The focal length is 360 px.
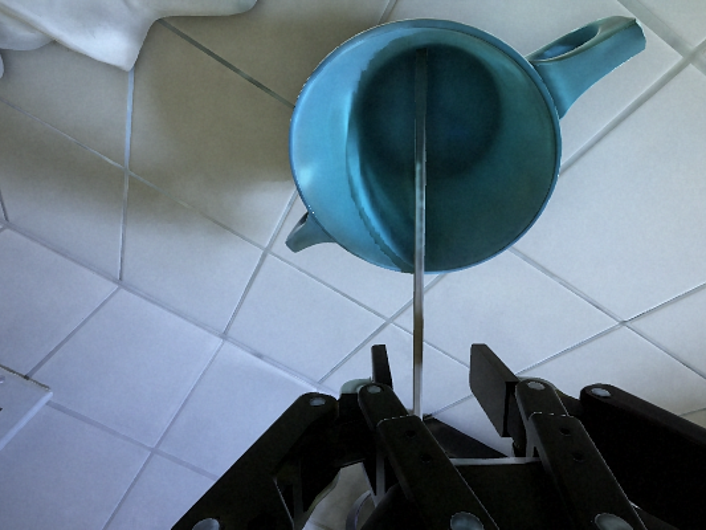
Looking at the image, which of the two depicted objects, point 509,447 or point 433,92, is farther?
point 509,447

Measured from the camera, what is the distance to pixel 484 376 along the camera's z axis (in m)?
0.147

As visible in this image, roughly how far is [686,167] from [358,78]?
0.516 feet

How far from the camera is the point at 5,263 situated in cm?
32.4

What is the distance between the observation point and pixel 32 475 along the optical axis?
0.256 m

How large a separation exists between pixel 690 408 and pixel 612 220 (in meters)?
0.192

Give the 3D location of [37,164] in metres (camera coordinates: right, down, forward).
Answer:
(-0.242, -0.077, 0.280)

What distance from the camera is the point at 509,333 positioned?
0.270 meters

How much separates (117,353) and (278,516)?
0.320 metres

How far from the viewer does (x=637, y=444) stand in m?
0.107

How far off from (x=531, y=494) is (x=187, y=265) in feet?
0.992

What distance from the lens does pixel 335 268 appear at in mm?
271

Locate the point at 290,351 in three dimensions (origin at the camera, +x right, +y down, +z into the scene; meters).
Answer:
(-0.063, 0.087, 0.366)

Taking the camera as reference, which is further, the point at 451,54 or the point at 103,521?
the point at 103,521

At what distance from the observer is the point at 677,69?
0.147 metres

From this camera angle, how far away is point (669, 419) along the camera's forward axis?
98 mm

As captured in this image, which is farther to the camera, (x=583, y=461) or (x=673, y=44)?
(x=673, y=44)
